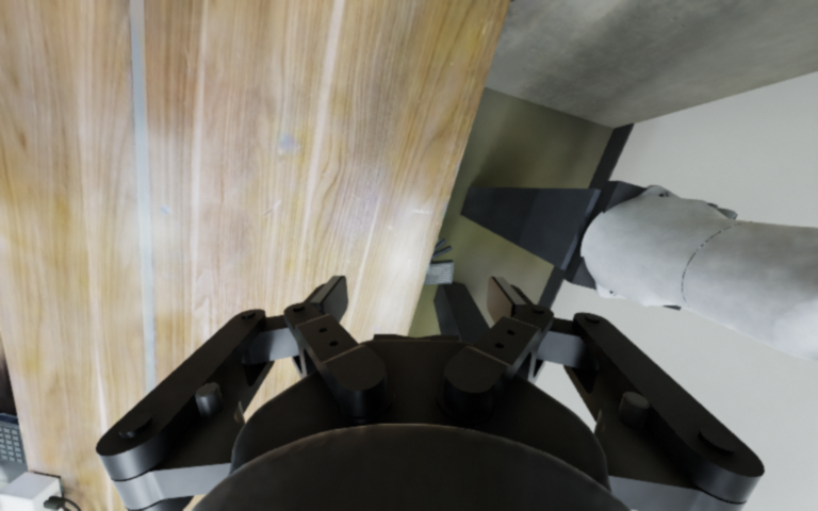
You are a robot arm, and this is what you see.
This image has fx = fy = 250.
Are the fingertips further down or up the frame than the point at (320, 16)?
Down
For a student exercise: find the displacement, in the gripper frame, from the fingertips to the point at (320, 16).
Left 13.4 cm, up 27.5 cm, forward 26.6 cm
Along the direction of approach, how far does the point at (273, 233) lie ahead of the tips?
25.4 cm
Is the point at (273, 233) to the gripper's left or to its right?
Left
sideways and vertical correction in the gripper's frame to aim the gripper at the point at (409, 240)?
Left 1.3 cm, down 3.3 cm
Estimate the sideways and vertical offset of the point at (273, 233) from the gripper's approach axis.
Left 24.1 cm, down 2.2 cm
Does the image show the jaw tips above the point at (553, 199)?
No
